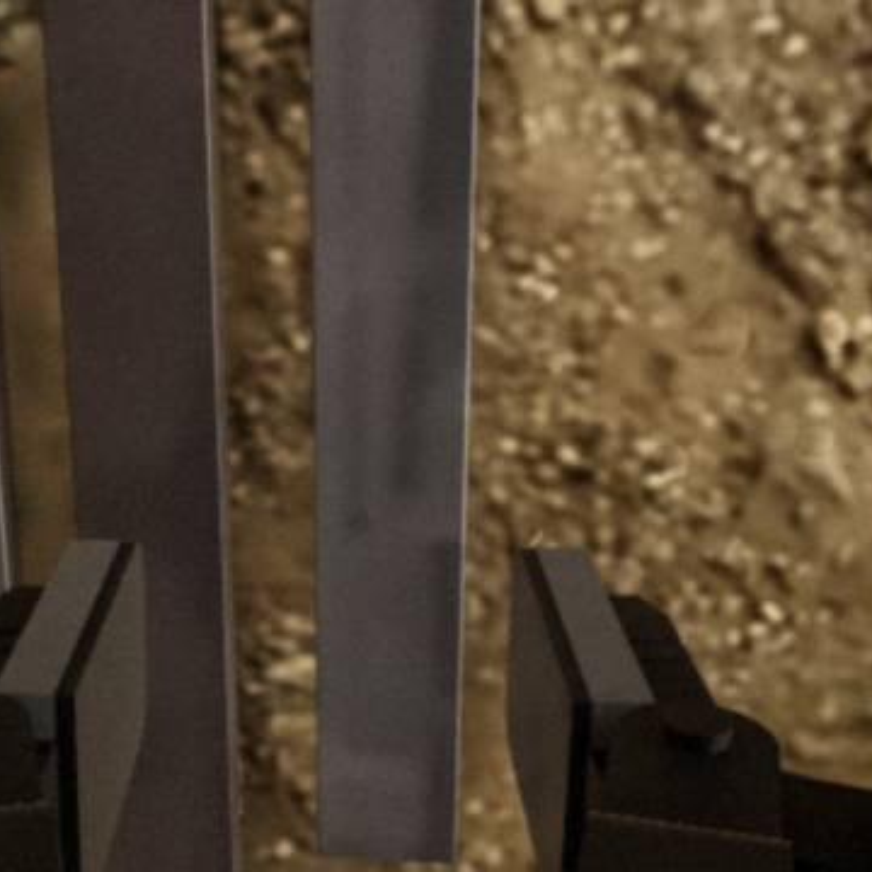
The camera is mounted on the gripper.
- what correction lines the end effector up with the spot at pixel (446, 98)? horizontal and vertical
(Unit: cm) Reply in plain English.
- Needs 1.7 centimetres right and 4.7 centimetres up to point at the spot at pixel (446, 98).
- what correction lines the end effector up with the spot at pixel (194, 274)? horizontal and vertical
(Unit: cm) Reply in plain English.
- Needs 2.1 centimetres left and 2.0 centimetres up to point at the spot at pixel (194, 274).
- how far is the spot at pixel (194, 274) in front of gripper along the direction its pointing
(Unit: cm) Answer in a sentence.
- The spot at pixel (194, 274) is 9.4 centimetres ahead.
- From the fingertips, how far forward (along the gripper axis) is the spot at pixel (446, 98)? (Unit: cm) Answer in a sentence.
- It's 9.1 centimetres.
